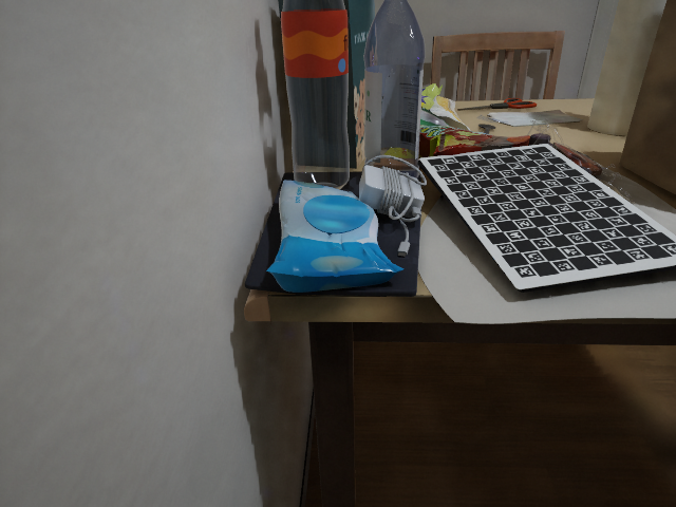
Query: Please determine how far apart the wooden chair at (x=539, y=42) and the red snack bag at (x=466, y=139) are.
Result: Approximately 49.3 inches
Query: How far is the spot at pixel (x=402, y=317) located from the blue wipes packet at (x=323, y=225)?
Result: Approximately 5.2 inches
Query: closer one? the white charger cable at (x=383, y=187) / the spot at pixel (x=226, y=443)
Result: The spot at pixel (x=226, y=443)
Query: Identify whichever of the clear tall bottle at (x=397, y=54) and the red snack bag at (x=466, y=139) lies farther from the camera.
Result: The red snack bag
